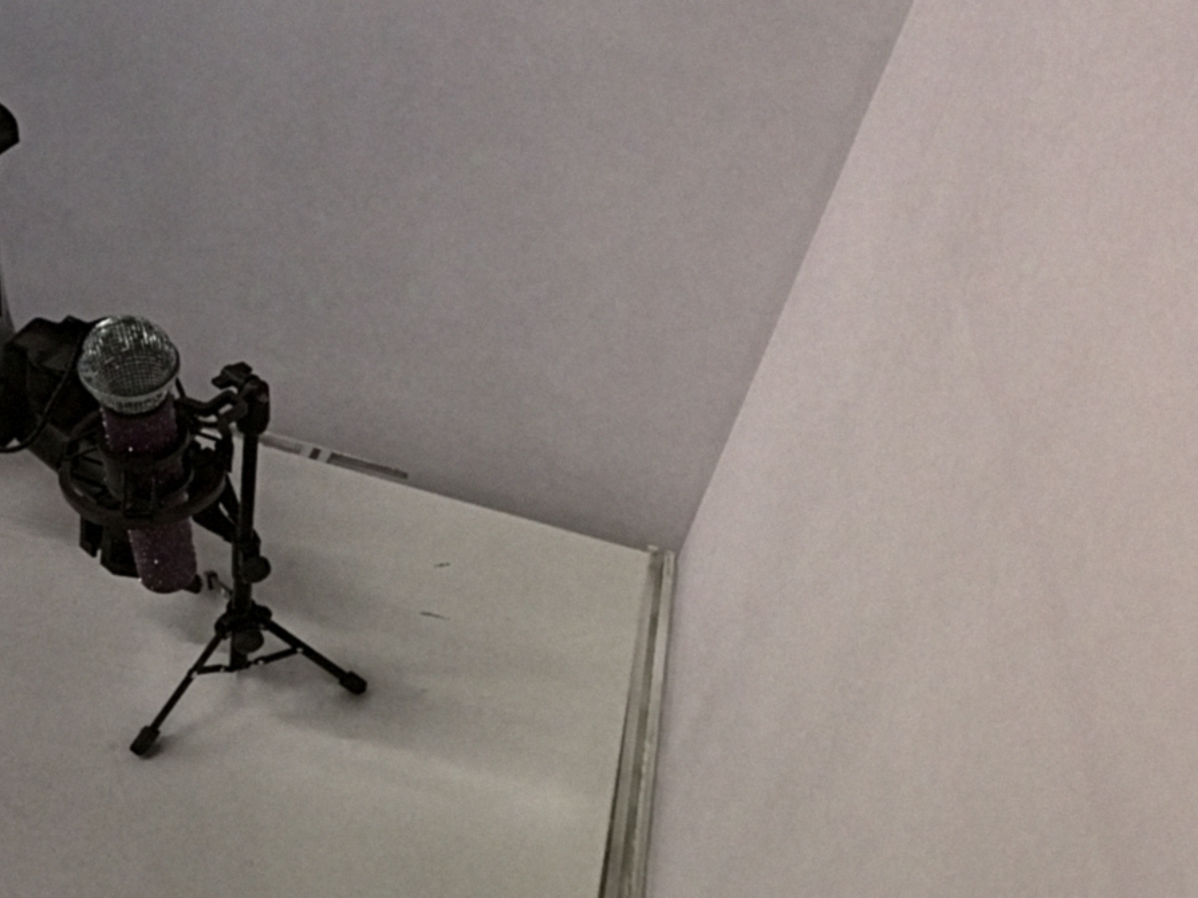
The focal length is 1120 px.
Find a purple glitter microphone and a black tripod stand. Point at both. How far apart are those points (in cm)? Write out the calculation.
Purple glitter microphone: pixel (141, 370), depth: about 60.1 cm
Black tripod stand: pixel (243, 609), depth: about 86.0 cm
Gap in the image plane: about 17.6 cm
Depth gap = 86.0 - 60.1 = 25.9 cm
Straight-line distance = sqrt(gap in the image plane^2 + depth gap^2) = sqrt(17.6^2 + 25.9^2) = 31.3 cm
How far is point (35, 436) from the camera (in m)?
0.820
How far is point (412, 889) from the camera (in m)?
0.815
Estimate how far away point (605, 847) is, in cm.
87.8
